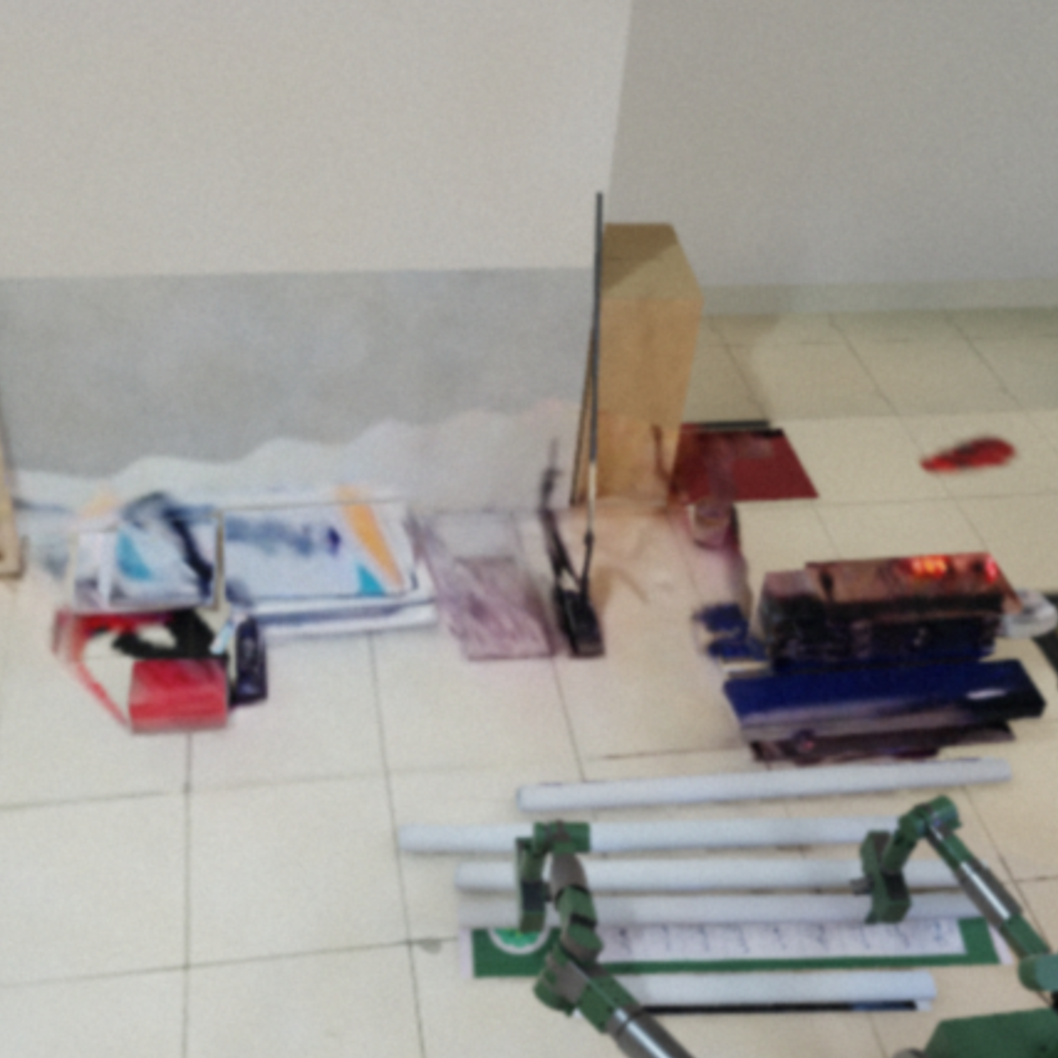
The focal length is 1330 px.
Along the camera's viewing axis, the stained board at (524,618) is 3.14m out.
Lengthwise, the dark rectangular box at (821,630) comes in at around 0.63m.
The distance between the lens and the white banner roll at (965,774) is 2.82m.
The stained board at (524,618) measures 0.24m across.
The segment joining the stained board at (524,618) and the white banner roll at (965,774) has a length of 1.03m.
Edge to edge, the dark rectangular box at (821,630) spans 0.43m.
